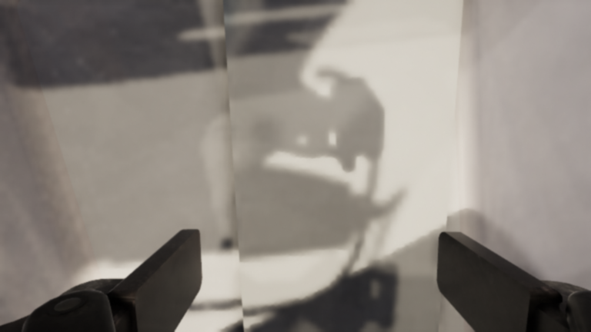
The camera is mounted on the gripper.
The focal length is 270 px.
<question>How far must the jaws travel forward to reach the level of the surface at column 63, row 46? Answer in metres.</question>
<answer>Around 0.052 metres forward.</answer>
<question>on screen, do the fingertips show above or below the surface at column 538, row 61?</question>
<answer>In the image, the fingertips are below the surface at column 538, row 61.</answer>
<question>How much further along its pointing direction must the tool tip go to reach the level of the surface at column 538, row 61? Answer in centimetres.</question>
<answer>I'd say 4.9 centimetres.</answer>
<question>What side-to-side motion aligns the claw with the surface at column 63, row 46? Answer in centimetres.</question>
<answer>13.2 centimetres to the left to line up with the surface at column 63, row 46.</answer>
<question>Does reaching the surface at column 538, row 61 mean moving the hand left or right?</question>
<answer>It's right for the surface at column 538, row 61.</answer>
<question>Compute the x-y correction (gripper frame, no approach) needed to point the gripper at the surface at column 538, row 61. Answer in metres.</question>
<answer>Aligning the claw with the surface at column 538, row 61 in the end effector's frame takes 0.120 metres to the right and 0.080 metres up.</answer>
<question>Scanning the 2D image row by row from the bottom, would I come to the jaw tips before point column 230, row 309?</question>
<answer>No.</answer>
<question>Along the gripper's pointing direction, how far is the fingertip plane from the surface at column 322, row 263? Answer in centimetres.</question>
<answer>About 7.5 centimetres, forward only.</answer>
